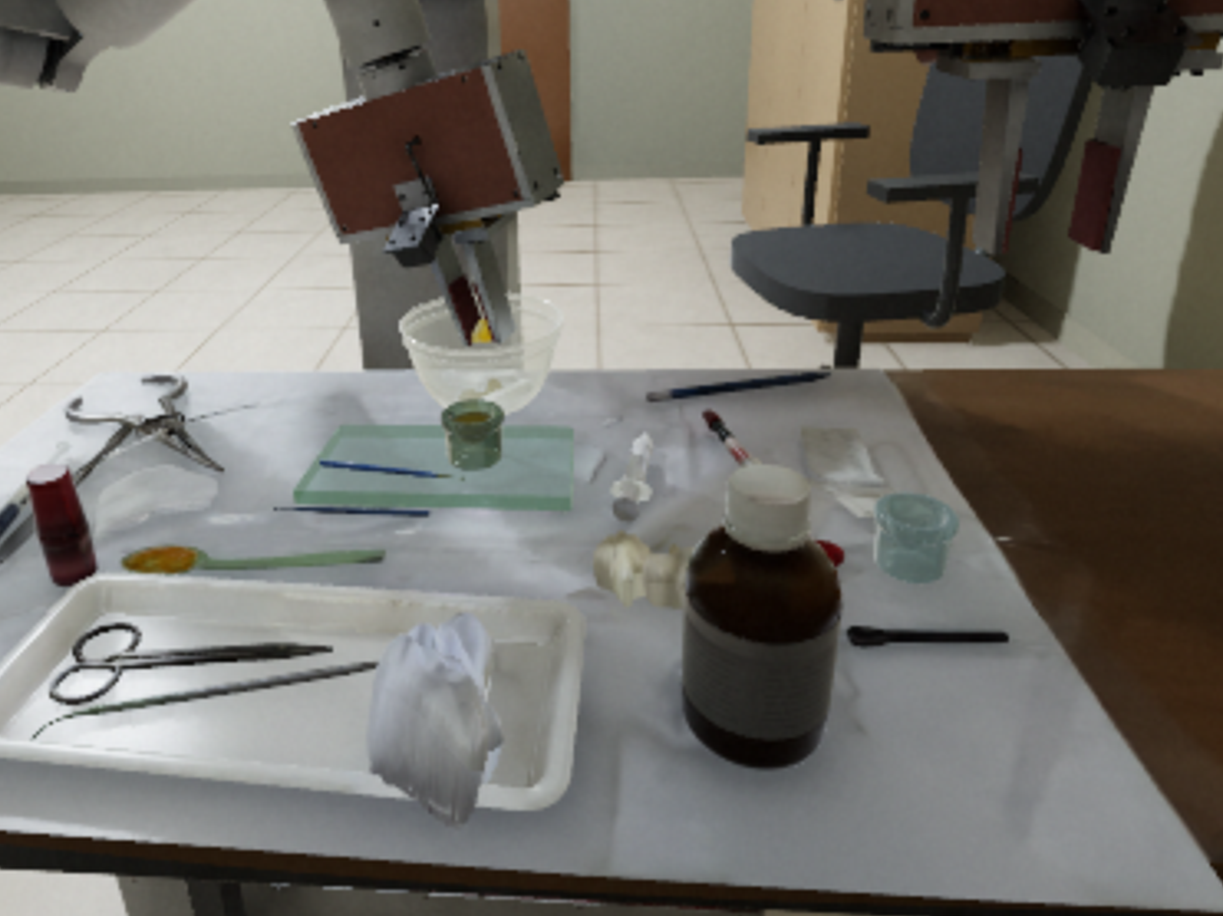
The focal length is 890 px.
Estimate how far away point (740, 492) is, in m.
0.297
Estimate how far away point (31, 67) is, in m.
0.662
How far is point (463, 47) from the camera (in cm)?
72.2
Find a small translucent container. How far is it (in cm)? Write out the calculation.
Location: (898, 538)
Edge pixels: (916, 494), (916, 583)
Span in pixels = 583 - 494 = 89 px
True span: about 4.2 cm
Distance = focal length * true span / span in pixels = 890 * 4.2 / 89 = 42.0 cm
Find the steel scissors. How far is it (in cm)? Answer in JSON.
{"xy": [136, 660], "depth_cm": 37.9}
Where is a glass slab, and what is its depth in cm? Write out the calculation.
Location: (538, 466)
Edge pixels: (306, 467), (573, 467)
Span in pixels = 573 - 306 = 267 px
True span: about 15.4 cm
Distance = focal length * true span / span in pixels = 890 * 15.4 / 267 = 51.3 cm
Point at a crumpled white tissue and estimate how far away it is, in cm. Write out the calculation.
Location: (440, 687)
Edge pixels: (420, 622), (444, 823)
Span in pixels = sqrt((444 - 420)^2 + (823 - 622)^2) = 202 px
True span: about 7.0 cm
Distance = focal length * true span / span in pixels = 890 * 7.0 / 202 = 30.8 cm
